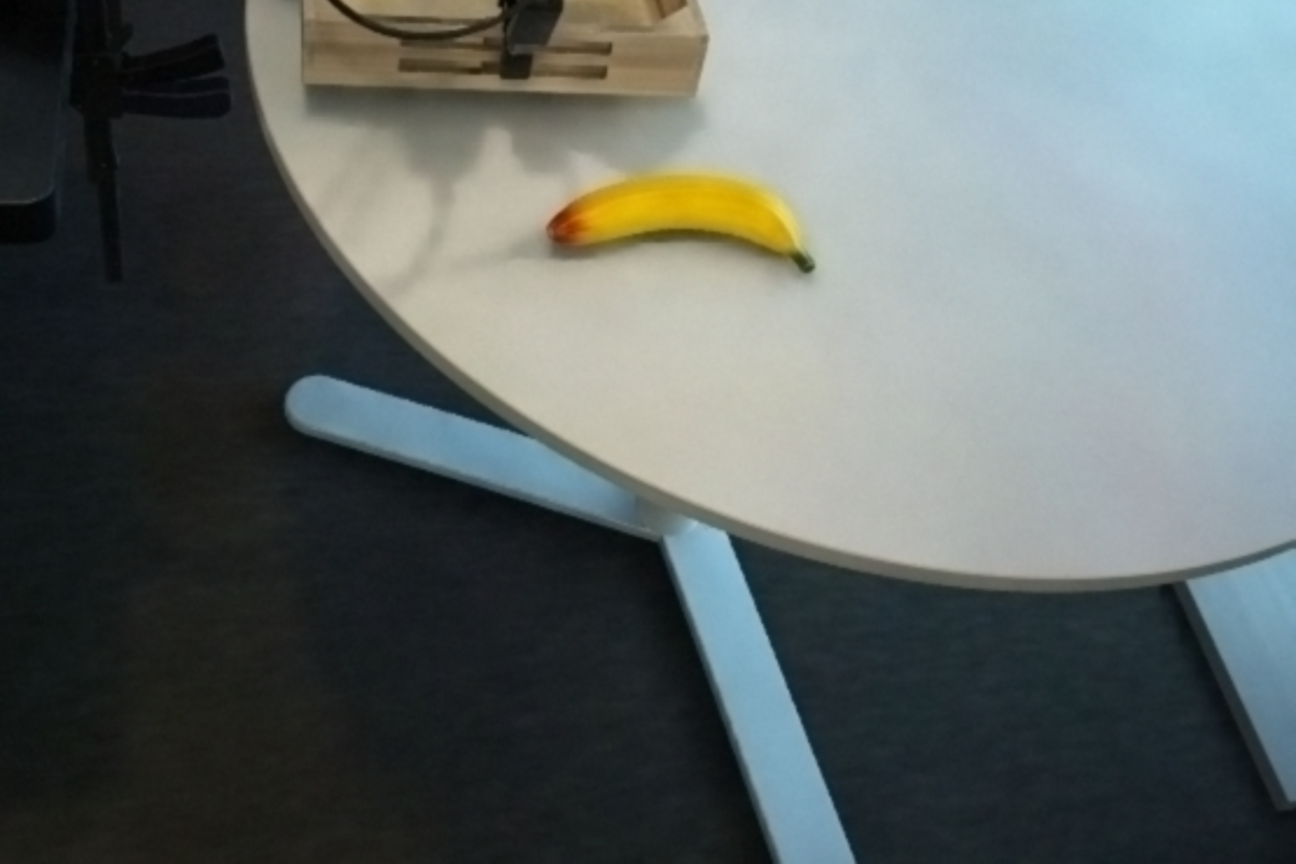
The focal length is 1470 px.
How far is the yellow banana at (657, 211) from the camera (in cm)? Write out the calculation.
Real size ≈ 15.8 cm
Edge pixels: (572, 201), (798, 228)
Size in the image = sqrt((798 - 572)^2 + (228 - 201)^2) = 228 px
Depth = focal length * real size / size in the image = 1470 * 15.8 / 228 = 101.9 cm
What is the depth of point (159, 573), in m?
1.62
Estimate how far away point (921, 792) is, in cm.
159.6
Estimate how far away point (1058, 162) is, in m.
1.13
